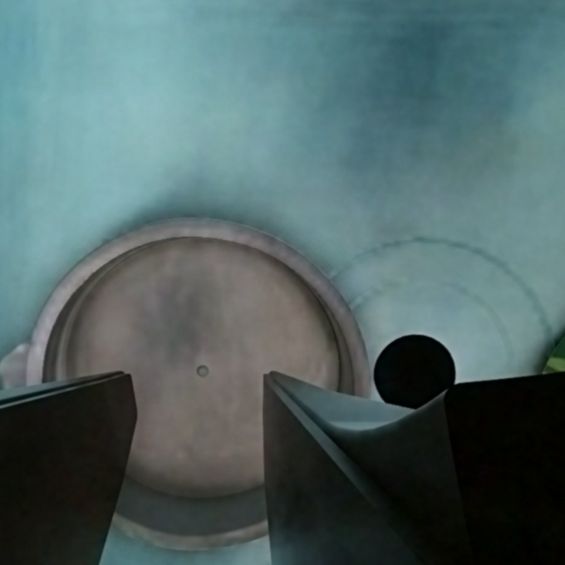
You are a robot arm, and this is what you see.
Q: does the surface at <281, 363> sit further than 20 centimetres away from the lens
Reply YES or NO.
A: NO
Q: the depth at the surface at <498, 81>? In cm, please. Roughly is fine.
A: 11
Q: Quick one: depth of the surface at <188, 218>? In cm, please. Roughly is fine.
A: 10
Q: Estimate the distance that separates the surface at <471, 213> and the surface at <281, 363>. In cm, please. Roughly is fine.
A: 5
Q: Length of the straight line joining the surface at <498, 81> and the surface at <125, 218>? In cm, please. Roughly is fine.
A: 8
Q: What is the depth value of the surface at <471, 213>? In cm, please. Roughly is fine.
A: 11
